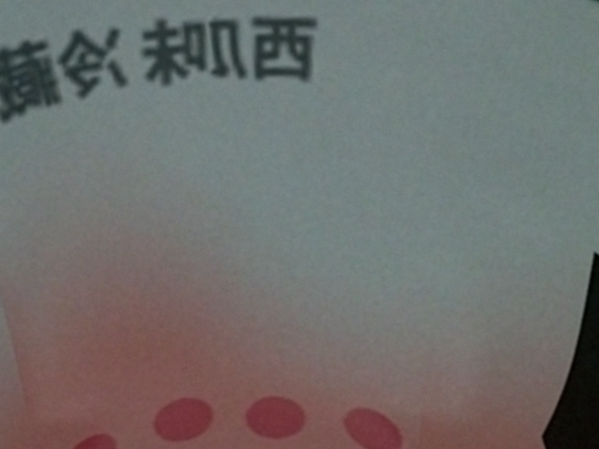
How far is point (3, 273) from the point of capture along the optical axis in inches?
2.99

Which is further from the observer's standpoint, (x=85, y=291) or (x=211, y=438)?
(x=211, y=438)

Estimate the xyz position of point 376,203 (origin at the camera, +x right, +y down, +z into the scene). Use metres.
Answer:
(0.008, -0.002, 0.083)

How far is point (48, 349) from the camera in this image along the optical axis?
0.09m

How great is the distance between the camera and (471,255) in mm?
80

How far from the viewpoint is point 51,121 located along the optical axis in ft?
0.24

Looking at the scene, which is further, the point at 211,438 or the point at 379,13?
the point at 211,438

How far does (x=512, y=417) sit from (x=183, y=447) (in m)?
0.05

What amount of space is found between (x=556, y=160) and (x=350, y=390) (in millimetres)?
43

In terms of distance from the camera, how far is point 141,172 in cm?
8.1

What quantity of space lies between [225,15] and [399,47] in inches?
0.62

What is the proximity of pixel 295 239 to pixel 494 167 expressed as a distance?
23 mm

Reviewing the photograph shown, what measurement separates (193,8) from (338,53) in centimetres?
1.4

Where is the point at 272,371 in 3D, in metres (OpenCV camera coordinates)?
(-0.003, 0.018, 0.102)

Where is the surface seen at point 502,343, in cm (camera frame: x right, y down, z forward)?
(2.0, 1.2, 8.2)

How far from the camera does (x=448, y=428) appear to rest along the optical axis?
3.77 inches

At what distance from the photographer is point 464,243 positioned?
8.0 centimetres

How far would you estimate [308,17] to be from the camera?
7.6cm

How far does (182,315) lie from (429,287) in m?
0.03

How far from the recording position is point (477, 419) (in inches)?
3.56
